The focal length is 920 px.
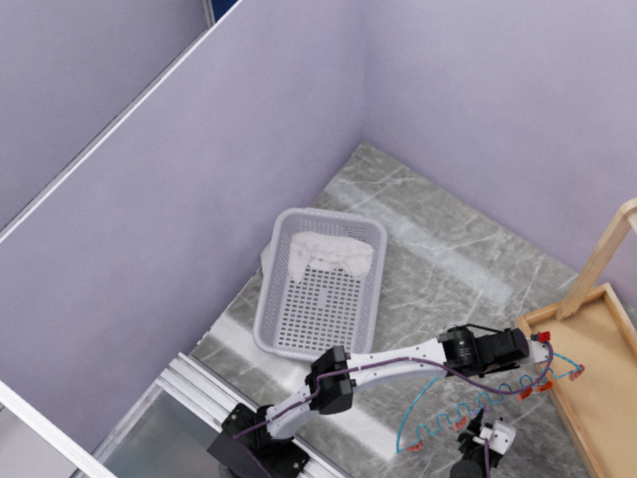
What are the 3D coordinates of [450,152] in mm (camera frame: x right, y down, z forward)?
(312, -203, 2158)

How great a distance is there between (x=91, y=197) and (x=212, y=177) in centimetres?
35.9

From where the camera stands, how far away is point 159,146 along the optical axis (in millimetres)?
1536

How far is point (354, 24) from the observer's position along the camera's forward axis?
193.0 centimetres

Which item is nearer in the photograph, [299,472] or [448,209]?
[299,472]

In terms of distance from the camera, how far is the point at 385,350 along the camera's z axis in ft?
7.011

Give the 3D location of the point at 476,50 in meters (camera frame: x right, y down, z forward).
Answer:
(0.314, -0.375, 1.807)

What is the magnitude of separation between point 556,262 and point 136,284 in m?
1.030

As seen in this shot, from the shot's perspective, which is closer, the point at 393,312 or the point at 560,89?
the point at 560,89

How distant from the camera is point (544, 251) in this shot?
223.0cm

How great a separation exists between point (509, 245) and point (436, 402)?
43.3 centimetres

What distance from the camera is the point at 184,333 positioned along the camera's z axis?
6.915 feet

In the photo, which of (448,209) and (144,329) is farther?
(448,209)

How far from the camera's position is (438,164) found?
223.5cm

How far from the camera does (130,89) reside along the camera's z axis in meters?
2.408

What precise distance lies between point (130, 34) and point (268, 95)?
650 millimetres

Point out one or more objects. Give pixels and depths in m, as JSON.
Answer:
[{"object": "plastic basket", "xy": [358, 344], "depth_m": 2.103}, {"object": "white cloth", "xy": [313, 255], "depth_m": 2.218}]

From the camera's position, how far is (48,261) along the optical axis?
1455 mm
